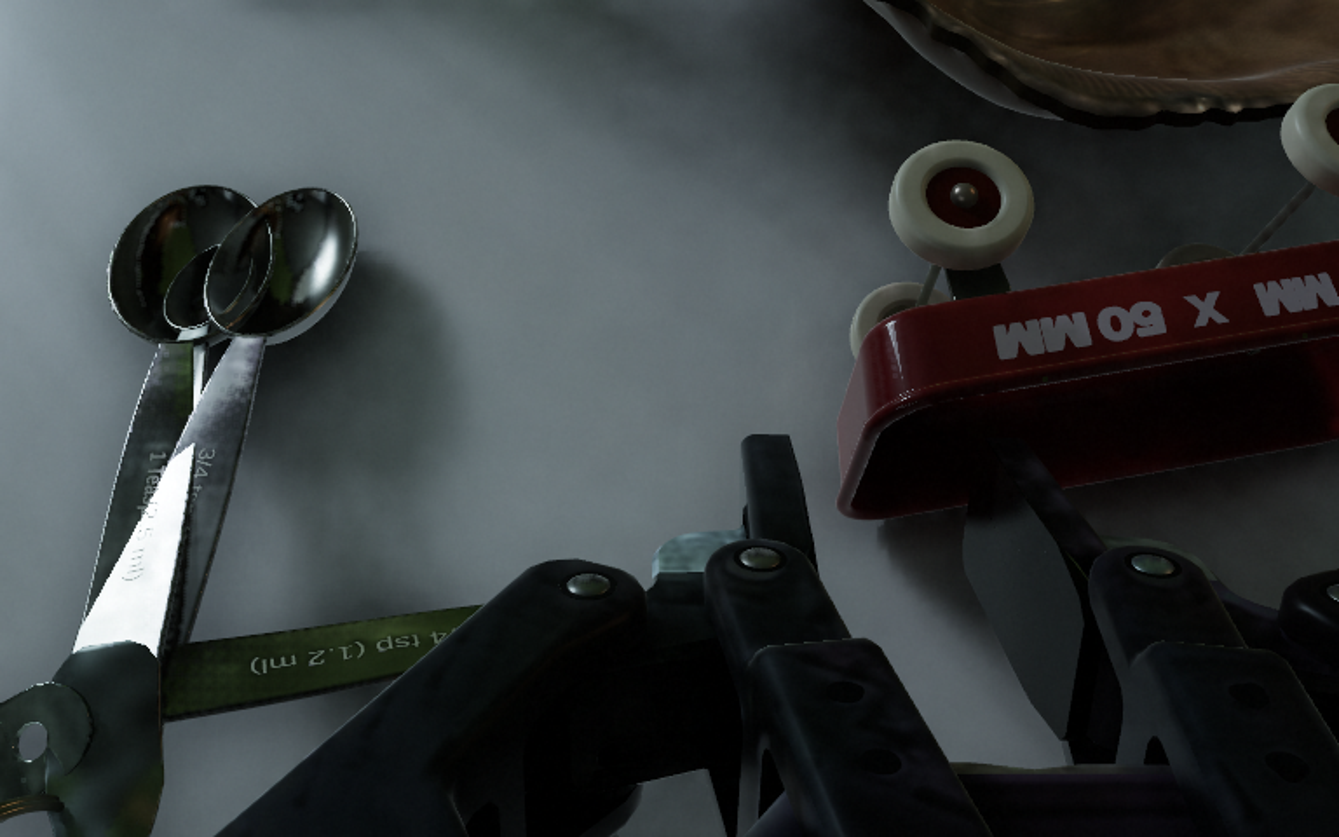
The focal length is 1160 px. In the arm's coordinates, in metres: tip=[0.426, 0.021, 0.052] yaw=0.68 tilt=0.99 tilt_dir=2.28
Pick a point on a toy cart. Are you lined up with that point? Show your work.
Toy cart: at (1188, 398)
Where the gripper would land, going straight down: (856, 587)
Offset right in the picture ≈ 0.061 m
Offset up in the picture ≈ 0.033 m
Picture right, in the arm's axes = (cos(yaw), sin(yaw)) = (cos(0.68), sin(0.68)) = (0.778, 0.629)
Picture up, in the arm's axes = (-sin(yaw), cos(yaw)) = (-0.629, 0.778)
Move = offset right * picture right + offset up * picture up = 0.061 * (0.778, 0.629) + 0.033 * (-0.629, 0.778) = (0.027, 0.064) m
New position = tip + move = (0.426, 0.021) + (0.027, 0.064) = (0.453, 0.085) m
Length of the move = sqrt(0.027^2 + 0.064^2) = 0.069 m
Lined up (within 0.02 m)? 0.069 >= 0.02, so no
